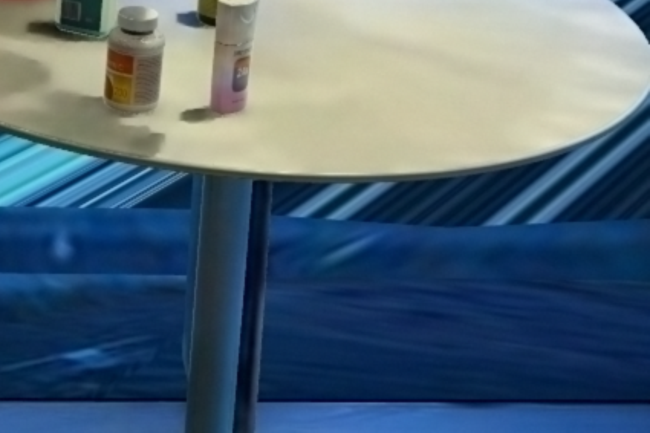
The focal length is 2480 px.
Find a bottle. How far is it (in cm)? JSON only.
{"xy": [138, 55], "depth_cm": 240.1}
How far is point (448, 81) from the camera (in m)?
2.578
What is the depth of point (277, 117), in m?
2.446
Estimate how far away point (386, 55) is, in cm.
263.7
